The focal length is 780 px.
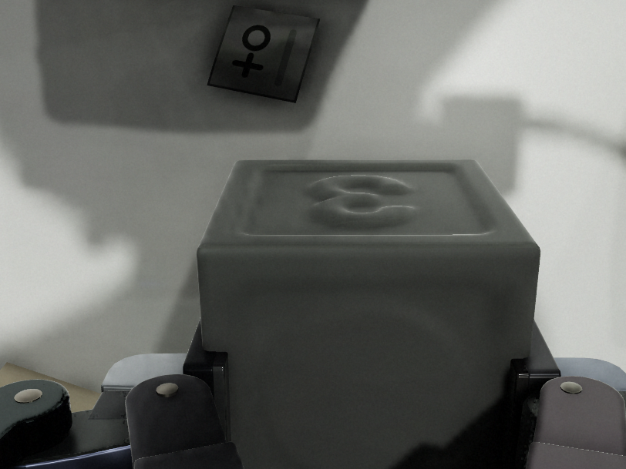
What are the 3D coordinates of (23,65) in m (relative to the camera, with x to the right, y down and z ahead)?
(-0.084, -0.049, 0.230)

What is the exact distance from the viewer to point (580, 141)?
231 mm

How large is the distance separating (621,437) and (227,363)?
59 millimetres

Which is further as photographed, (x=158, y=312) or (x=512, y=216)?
(x=158, y=312)

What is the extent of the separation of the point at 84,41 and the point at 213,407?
15.1 cm

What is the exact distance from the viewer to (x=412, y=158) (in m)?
0.23

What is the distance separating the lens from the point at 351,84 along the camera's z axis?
0.748 feet

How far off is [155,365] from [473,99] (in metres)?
0.14

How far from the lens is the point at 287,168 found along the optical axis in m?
0.16

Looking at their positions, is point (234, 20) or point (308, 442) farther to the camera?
point (234, 20)

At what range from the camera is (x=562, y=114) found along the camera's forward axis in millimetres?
229

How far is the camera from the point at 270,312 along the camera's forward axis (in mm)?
123

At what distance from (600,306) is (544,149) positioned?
56mm

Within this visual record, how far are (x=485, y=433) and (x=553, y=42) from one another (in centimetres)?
13.4

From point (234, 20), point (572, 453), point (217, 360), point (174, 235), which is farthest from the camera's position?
point (174, 235)

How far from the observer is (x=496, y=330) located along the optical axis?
12.3cm

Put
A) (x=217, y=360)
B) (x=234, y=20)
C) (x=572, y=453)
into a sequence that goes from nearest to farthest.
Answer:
(x=572, y=453) → (x=217, y=360) → (x=234, y=20)

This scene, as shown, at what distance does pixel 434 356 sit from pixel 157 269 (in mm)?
143

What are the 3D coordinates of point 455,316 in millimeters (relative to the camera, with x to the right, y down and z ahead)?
(22, 13, 122)

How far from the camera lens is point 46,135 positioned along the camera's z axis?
9.29 inches

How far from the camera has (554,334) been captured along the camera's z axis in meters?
0.25

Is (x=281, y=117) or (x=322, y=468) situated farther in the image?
(x=281, y=117)

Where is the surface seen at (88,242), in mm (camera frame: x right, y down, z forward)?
(-71, 2, 247)
